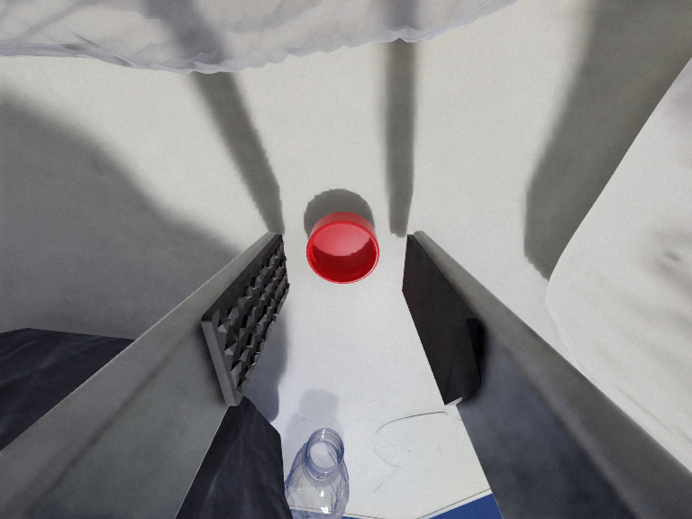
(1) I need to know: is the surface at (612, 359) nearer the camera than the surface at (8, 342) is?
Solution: Yes.
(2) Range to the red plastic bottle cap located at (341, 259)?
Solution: 111 millimeters.
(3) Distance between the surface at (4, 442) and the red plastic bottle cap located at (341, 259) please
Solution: 127 millimeters.
